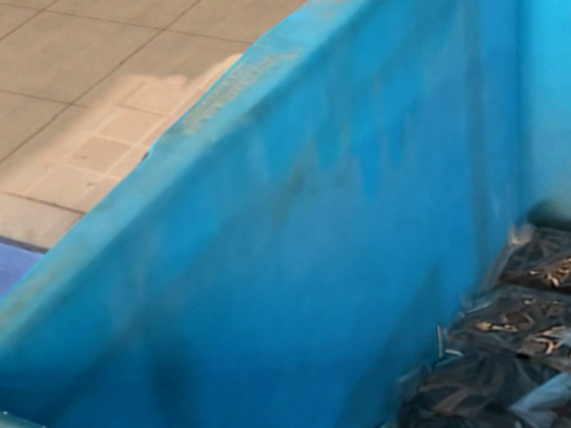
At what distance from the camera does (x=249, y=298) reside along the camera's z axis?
1.518 ft

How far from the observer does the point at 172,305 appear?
0.421 m

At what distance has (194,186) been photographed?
416 millimetres

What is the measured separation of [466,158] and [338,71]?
0.520 ft

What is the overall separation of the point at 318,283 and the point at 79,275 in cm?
15.0

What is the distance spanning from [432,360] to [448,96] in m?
0.145

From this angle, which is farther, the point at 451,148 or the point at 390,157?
the point at 451,148

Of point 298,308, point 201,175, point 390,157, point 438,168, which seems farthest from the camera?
point 438,168

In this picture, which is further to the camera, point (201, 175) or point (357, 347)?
point (357, 347)

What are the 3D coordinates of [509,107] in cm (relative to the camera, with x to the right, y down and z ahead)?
(12.1, -5.8, 65.9)

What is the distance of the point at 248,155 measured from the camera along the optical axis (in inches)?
17.31

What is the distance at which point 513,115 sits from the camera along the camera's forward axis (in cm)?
66.7

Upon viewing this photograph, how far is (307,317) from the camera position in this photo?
0.507 m

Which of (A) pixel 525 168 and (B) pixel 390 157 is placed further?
(A) pixel 525 168

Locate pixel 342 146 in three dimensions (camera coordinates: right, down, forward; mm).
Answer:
(23, -27, 499)

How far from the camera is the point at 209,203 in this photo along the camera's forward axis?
0.426m

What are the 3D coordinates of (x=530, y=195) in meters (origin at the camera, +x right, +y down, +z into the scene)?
(0.141, -0.011, 0.705)

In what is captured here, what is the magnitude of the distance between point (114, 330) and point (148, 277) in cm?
2.1

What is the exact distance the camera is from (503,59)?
0.635 meters

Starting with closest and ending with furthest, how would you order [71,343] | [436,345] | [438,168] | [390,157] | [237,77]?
[71,343], [237,77], [390,157], [438,168], [436,345]

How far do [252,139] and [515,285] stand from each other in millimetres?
276

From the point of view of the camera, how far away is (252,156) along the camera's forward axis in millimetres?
442

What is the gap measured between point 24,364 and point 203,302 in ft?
0.285
